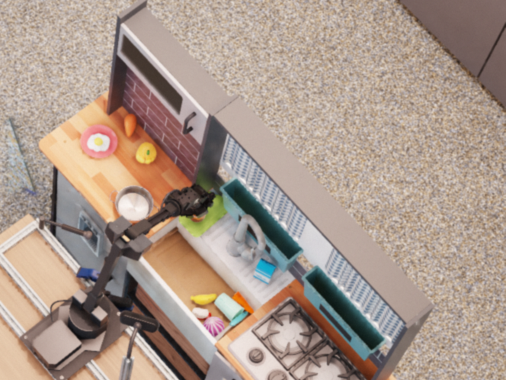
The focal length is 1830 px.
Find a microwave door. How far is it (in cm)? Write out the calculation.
Pixel: (177, 97)
Edges: (118, 41), (204, 133)
Apparent span = √((204 − 118)² + (133 − 41)²) = 126 px
Actual span ≈ 31.2 cm
Distance from the camera = focal length × actual span ÷ apparent span = 1830 × 31.2 ÷ 126 = 453.1 cm
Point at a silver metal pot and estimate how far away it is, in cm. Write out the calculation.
Pixel: (133, 196)
Edges: (117, 211), (150, 193)
Apparent span = √((150 − 117)² + (211 − 193)²) = 38 px
Actual span ≈ 9.8 cm
Distance from the camera = focal length × actual span ÷ apparent span = 1830 × 9.8 ÷ 38 = 471.9 cm
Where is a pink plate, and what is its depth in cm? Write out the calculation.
Pixel: (113, 143)
Edges: (80, 141), (117, 141)
Apparent span = 117 − 80 = 37 px
Actual span ≈ 9.6 cm
Distance from the camera = focal length × actual span ÷ apparent span = 1830 × 9.6 ÷ 37 = 474.8 cm
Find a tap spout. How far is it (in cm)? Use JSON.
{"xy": [256, 227], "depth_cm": 442.9}
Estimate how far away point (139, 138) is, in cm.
476.3
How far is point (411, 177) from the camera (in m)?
5.350
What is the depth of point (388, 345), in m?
4.410
